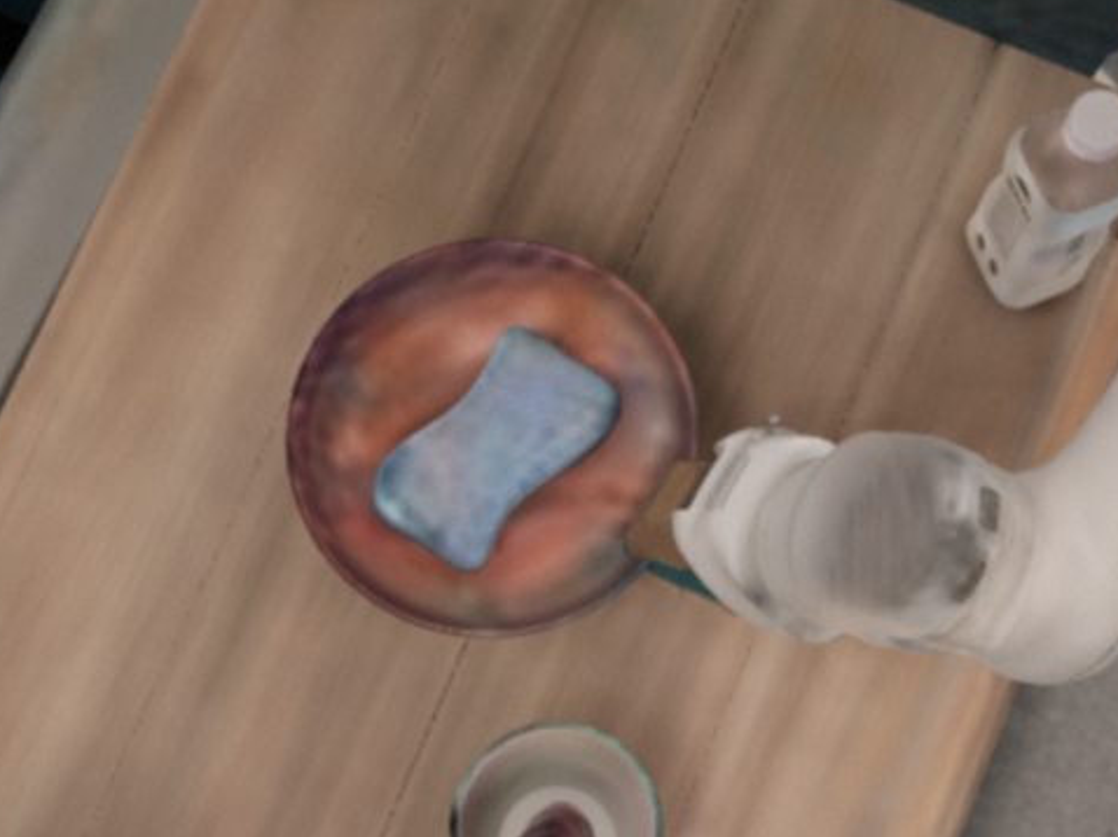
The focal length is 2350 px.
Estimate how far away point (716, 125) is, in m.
1.375
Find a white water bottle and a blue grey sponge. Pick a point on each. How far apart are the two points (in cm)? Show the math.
White water bottle: at (1060, 216), depth ≈ 120.1 cm
Blue grey sponge: at (508, 410), depth ≈ 120.0 cm
Gap across the image ≈ 29.9 cm
Depth gap = 120.1 - 120.0 = 0.1 cm
Total distance = sqrt(gap across the image^2 + depth gap^2) = sqrt(29.9^2 + 0.1^2) = 29.9 cm
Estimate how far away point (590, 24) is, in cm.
138.7
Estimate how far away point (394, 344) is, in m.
1.221
